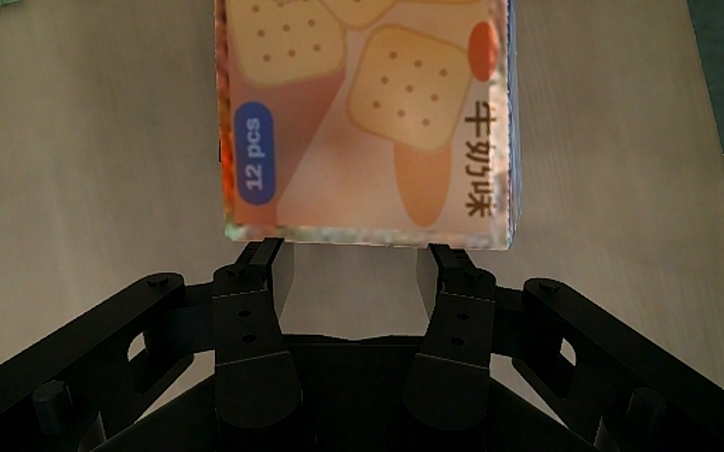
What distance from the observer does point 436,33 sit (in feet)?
0.44

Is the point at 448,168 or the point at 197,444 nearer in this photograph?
the point at 197,444

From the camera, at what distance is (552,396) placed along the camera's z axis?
0.10 metres

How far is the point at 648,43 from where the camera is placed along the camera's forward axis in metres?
0.22

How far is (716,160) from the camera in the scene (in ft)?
0.71

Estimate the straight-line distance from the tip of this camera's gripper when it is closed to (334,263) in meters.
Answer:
0.06

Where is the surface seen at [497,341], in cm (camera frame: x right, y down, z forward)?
(3.6, 3.1, 11.2)

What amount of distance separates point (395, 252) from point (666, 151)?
0.15 meters

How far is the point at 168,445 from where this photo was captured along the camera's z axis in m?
0.06

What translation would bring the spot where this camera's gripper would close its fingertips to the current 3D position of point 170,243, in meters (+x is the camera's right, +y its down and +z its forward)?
(-0.094, -0.002, 0.057)

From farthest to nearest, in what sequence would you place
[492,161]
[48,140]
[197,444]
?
[48,140] → [492,161] → [197,444]

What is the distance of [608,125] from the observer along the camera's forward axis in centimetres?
21.6

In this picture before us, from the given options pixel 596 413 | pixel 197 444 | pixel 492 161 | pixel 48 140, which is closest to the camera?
pixel 197 444

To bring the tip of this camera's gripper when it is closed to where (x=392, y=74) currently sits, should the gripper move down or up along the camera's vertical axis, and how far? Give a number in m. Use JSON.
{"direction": "up", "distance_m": 0.060}

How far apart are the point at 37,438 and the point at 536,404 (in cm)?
21.0

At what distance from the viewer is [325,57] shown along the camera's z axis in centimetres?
13.8

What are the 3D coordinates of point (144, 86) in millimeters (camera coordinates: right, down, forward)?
(-109, -70, 213)

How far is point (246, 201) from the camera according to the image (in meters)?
0.14

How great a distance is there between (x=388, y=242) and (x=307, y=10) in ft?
0.26

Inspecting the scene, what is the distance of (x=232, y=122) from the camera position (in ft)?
0.46

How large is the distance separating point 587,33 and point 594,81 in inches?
0.98

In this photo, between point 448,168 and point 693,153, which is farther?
point 693,153

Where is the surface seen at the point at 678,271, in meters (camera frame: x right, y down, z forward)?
(0.162, 0.023, 0.216)

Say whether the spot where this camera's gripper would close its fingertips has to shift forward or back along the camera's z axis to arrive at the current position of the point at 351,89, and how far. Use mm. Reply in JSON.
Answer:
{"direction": "back", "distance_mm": 18}

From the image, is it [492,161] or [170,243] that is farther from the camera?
[170,243]

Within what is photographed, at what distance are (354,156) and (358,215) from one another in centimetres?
2.0

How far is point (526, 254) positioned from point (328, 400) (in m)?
0.17
